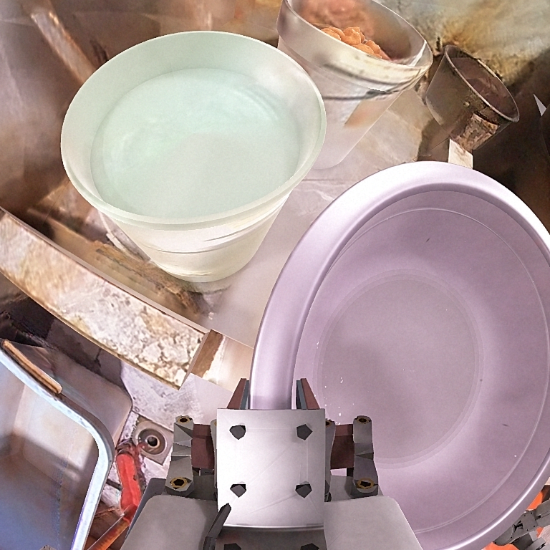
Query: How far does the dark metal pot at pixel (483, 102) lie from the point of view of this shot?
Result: That's 47.3 centimetres.
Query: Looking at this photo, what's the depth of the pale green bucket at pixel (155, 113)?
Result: About 30.8 centimetres from the camera.
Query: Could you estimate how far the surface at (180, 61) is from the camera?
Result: Roughly 31.6 centimetres.
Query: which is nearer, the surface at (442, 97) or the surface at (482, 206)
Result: The surface at (482, 206) is nearer the lens.
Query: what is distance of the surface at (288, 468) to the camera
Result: 5.9 centimetres, roughly.
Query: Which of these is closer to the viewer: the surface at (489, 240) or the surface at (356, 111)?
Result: The surface at (489, 240) is closer to the camera.
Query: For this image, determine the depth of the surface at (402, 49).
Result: Roughly 42.1 centimetres from the viewpoint.
